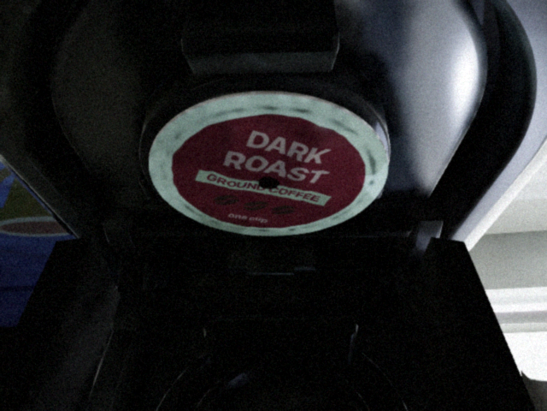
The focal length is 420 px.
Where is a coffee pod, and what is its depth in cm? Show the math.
Position in the image: (249, 162)
Edges: (148, 163), (387, 163)
Size in the image = 387 − 148 = 239 px
Real size ≈ 4.8 cm
Depth = focal length × real size / size in the image = 420 × 4.8 / 239 = 8.4 cm
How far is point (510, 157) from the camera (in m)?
0.091
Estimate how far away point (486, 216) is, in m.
0.113
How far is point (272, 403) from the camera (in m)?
0.123
